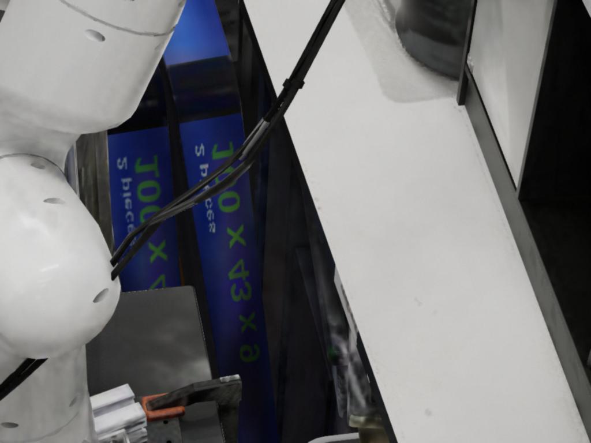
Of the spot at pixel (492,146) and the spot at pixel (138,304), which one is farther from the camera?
spot at pixel (492,146)
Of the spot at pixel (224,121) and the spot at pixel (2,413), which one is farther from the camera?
spot at pixel (224,121)
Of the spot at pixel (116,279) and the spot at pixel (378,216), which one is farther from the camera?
spot at pixel (378,216)
